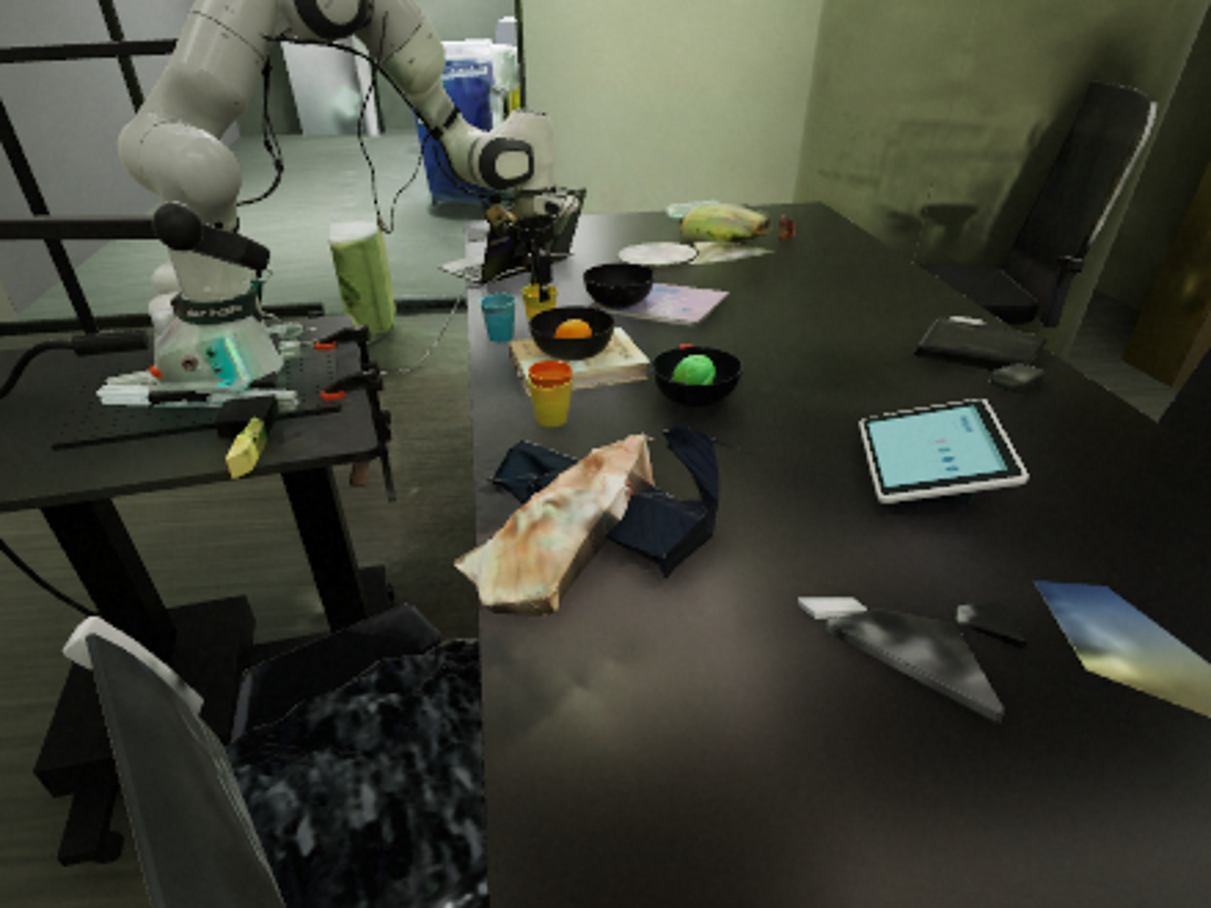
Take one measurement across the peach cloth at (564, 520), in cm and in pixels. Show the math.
Real span ≈ 11.9 cm
Edge pixels: (541, 493), (594, 555)
Apparent span = √((594 − 541)² + (555 − 493)²) = 82 px
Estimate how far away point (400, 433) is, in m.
2.86
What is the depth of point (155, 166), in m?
1.08
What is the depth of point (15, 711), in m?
1.82
